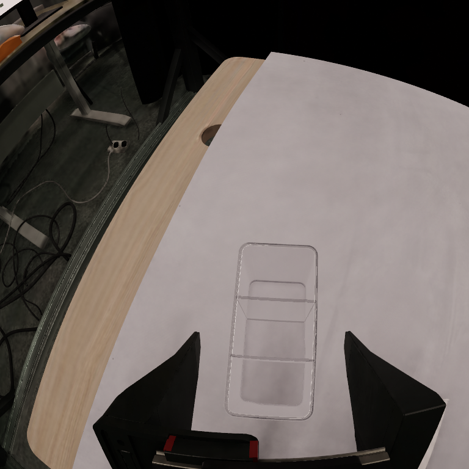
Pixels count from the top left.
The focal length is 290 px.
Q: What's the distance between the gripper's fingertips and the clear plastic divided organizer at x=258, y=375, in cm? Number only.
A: 2.6
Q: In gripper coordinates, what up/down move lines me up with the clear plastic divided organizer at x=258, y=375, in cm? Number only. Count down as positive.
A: 2.3
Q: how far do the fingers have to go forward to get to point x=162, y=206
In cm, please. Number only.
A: 22.4
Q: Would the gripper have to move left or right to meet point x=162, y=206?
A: left
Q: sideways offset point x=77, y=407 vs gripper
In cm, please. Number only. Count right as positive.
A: -23.5
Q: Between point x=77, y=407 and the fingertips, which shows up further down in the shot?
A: point x=77, y=407
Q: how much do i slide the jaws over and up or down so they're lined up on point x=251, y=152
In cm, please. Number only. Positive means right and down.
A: (-2.2, -15.1)
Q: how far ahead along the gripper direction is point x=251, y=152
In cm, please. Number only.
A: 24.5
